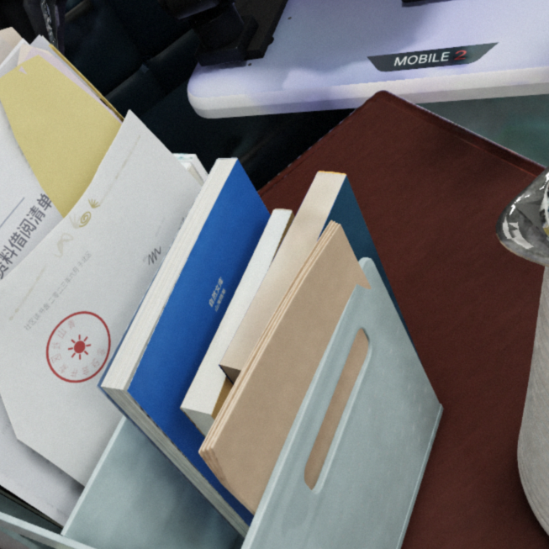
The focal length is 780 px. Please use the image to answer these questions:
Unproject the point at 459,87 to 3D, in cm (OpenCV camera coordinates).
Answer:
(20.2, -20.4, 84.9)

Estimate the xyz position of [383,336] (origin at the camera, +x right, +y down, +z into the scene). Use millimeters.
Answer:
(67, 38, 475)

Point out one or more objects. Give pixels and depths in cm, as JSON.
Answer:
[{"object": "brown stationery", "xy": [275, 404], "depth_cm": 37.6}, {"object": "yellow folder", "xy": [46, 103], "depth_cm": 47.5}]

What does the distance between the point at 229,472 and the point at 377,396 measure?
152 millimetres

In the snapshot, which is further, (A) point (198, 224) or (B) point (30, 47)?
(B) point (30, 47)

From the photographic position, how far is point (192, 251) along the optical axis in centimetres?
43.2

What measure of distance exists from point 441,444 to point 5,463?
299mm

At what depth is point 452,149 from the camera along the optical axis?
74.4 cm

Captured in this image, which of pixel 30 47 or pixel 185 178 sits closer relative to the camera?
pixel 30 47

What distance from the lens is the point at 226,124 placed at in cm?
153.5

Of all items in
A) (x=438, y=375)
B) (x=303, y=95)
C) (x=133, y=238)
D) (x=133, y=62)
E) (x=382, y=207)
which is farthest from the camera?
(x=133, y=62)

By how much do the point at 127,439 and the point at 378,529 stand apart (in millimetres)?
168

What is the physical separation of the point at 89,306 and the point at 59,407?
0.062m

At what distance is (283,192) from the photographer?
801 mm

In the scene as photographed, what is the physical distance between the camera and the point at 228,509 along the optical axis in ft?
1.592

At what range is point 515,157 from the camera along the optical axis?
0.708 m

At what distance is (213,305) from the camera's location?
1.481ft

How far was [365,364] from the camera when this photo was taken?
0.458 metres
